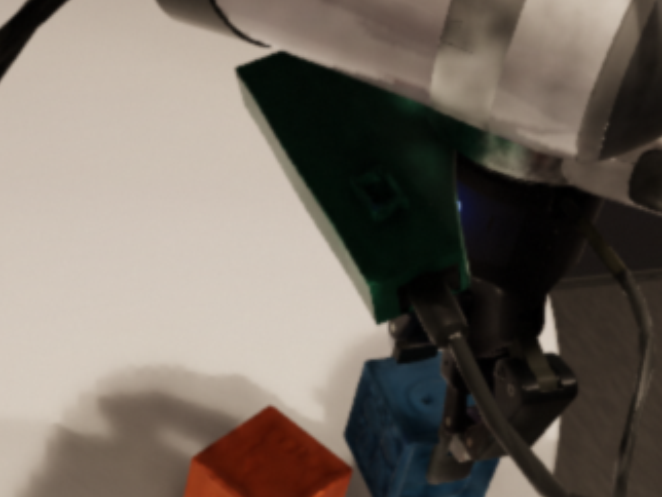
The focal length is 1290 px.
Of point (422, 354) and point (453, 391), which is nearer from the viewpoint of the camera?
point (453, 391)

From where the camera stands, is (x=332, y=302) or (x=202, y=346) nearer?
(x=202, y=346)

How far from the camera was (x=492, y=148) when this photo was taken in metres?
0.466

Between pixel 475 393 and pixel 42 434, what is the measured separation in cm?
32.0

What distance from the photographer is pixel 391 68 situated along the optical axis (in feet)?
1.196

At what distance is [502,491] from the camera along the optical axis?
67.5 centimetres

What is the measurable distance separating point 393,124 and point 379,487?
20.2cm

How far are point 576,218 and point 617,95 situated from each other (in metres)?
0.142

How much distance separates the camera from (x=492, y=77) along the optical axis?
34.8 centimetres

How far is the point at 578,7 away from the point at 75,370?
42.4 centimetres

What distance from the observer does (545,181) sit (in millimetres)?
468

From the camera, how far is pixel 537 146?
1.210ft

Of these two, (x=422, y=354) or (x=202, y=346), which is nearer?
(x=422, y=354)

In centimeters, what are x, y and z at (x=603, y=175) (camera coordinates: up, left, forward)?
(2.6, -9.8, 46.3)

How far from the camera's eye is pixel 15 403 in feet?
2.156

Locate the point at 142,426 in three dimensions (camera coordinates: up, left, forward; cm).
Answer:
(-9.1, 9.6, 66.2)

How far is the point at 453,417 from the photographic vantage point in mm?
557
